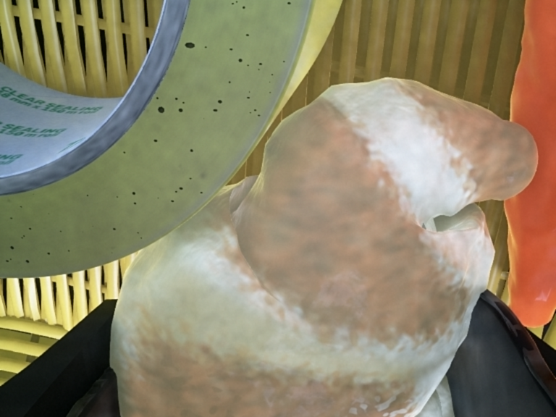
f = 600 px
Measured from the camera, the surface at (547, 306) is 4.4 inches away.
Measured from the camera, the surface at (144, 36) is 4.9 inches away.
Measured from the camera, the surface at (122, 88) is 5.1 inches away.
